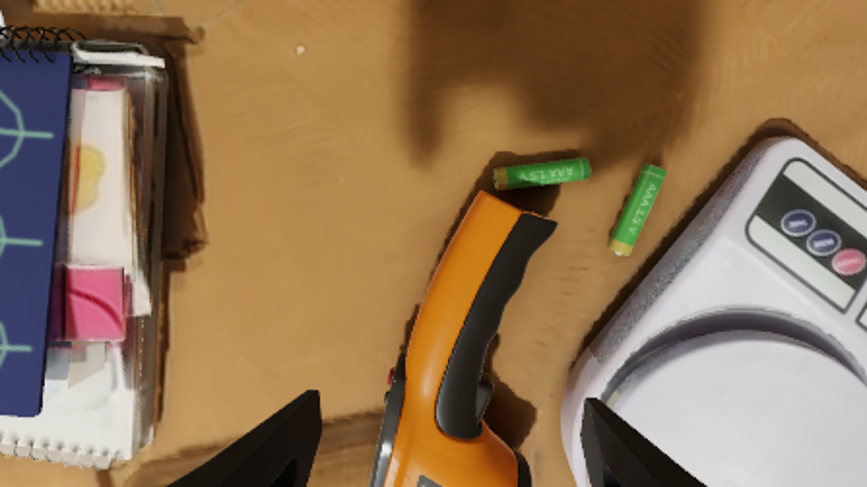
Can you tell how far the spot at pixel (220, 2) is from the camera, in inches?
6.7 inches
Robot, how far forward along the approach axis is the pink paper at pixel (82, 297) from your fingertips, in inches?
2.1 inches
My fingers vs the pink paper at pixel (82, 297): how far apart, left to right, in inches?
6.1 inches left
How far to the side of the end effector does the green battery at pixel (557, 171) lie, in inches?
1.8 inches right
what correction lines the end effector up with the orange infrared thermometer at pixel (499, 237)? horizontal and vertical
Report lengths in inches.
0.7 inches right and 1.0 inches up
